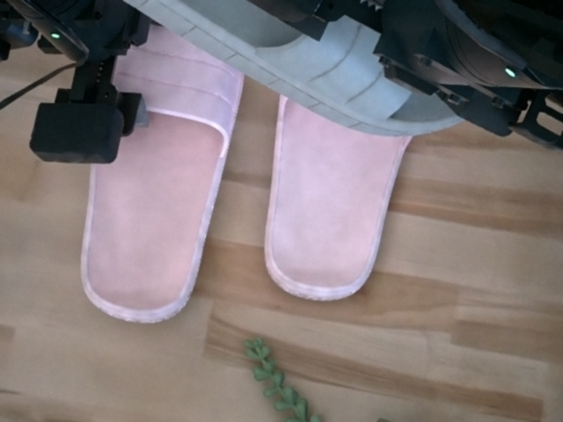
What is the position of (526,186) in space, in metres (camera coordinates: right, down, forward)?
(0.175, -0.017, 1.133)

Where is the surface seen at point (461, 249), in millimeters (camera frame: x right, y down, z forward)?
(126, 27, 1117)

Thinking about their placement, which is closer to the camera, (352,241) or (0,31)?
(0,31)

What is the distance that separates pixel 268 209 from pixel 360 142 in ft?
0.27

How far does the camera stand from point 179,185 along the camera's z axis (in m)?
1.07

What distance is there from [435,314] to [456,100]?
415 millimetres

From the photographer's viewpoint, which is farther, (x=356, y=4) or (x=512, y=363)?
(x=512, y=363)

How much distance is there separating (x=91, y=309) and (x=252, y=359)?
115 mm

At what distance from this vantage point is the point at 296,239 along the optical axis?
3.565ft

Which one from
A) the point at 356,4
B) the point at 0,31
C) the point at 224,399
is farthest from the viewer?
the point at 224,399

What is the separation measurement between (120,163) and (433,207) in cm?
22.5

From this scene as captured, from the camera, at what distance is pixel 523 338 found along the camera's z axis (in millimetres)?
1100

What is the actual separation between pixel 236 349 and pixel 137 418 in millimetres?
82

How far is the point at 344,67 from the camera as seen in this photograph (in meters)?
0.76

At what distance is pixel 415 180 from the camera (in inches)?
44.48

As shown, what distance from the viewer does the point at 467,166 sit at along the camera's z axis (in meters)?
1.14

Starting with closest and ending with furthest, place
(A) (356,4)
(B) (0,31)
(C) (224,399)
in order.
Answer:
(A) (356,4) → (B) (0,31) → (C) (224,399)

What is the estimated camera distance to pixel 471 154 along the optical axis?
1.14 meters

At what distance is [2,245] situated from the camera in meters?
1.10

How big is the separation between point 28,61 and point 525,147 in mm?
362

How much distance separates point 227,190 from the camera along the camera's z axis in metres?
1.12

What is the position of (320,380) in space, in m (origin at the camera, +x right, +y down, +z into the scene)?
(0.027, 0.115, 1.083)

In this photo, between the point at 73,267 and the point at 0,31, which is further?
the point at 73,267
